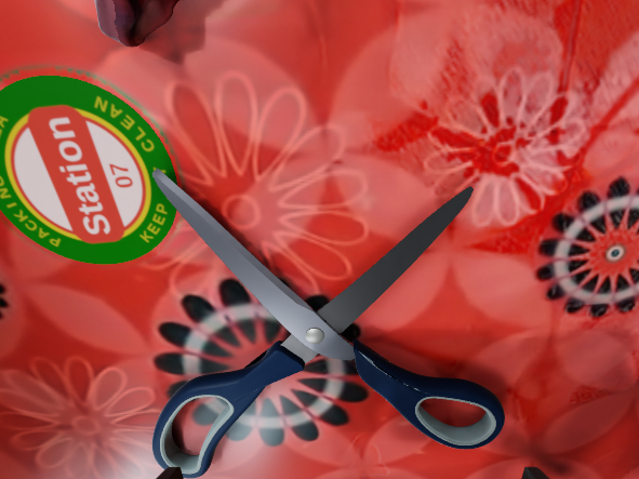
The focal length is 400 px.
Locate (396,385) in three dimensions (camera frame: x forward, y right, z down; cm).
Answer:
(18.1, 3.7, 6.9)

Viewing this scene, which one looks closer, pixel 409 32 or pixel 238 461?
pixel 409 32

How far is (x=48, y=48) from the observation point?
0.15 metres

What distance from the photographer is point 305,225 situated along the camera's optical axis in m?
0.17

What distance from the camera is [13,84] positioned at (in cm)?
15.3

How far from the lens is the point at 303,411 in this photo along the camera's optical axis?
206 millimetres

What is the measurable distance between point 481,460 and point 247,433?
0.13 meters

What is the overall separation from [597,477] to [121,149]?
294 mm

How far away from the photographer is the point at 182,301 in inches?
7.25

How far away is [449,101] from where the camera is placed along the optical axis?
141 millimetres

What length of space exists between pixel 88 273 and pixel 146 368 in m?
0.06

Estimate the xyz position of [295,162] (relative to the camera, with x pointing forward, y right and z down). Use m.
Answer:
(0.155, -0.008, -0.029)

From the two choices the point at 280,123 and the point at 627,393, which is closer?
the point at 280,123

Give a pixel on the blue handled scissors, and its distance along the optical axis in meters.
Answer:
(408, 394), 0.182 meters

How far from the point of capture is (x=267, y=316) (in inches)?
7.24

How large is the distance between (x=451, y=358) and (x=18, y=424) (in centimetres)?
23.2

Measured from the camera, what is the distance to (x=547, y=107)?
13.9 cm

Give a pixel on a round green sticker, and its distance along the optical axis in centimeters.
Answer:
(92, 211), 17.0 centimeters

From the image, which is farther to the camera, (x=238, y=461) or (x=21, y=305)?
(x=238, y=461)
